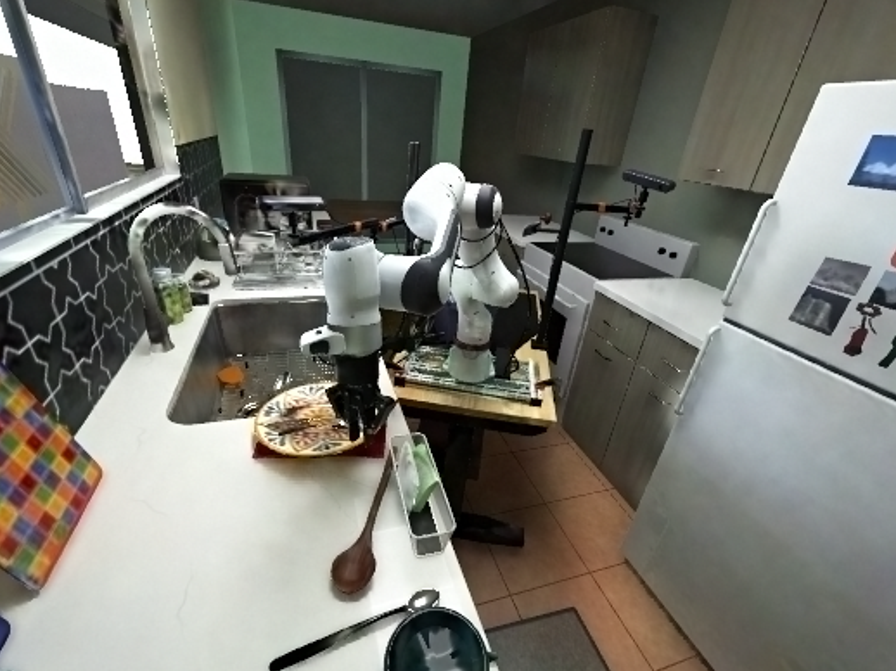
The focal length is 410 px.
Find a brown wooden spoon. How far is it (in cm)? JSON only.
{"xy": [355, 564], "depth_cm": 62.2}
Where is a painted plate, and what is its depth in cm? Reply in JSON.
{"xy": [320, 443], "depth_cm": 82.5}
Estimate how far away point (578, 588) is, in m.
1.576
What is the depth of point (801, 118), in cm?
139.2
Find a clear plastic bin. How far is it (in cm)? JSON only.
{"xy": [435, 526], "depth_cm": 69.5}
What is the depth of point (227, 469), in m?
0.774
